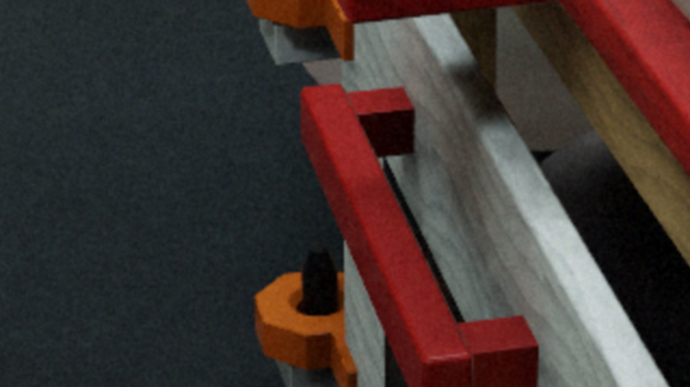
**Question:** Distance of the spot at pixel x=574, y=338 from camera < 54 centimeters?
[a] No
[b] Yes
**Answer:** b

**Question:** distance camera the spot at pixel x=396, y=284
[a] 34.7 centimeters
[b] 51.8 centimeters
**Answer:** a

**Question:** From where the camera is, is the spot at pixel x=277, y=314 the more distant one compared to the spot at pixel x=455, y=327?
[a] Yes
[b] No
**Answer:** a

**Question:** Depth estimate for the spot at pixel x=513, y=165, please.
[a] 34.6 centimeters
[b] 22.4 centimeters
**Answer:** a

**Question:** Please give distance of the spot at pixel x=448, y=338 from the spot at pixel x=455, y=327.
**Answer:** 0.3 centimeters

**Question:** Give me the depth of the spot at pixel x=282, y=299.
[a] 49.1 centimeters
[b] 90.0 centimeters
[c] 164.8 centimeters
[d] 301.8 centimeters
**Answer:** a

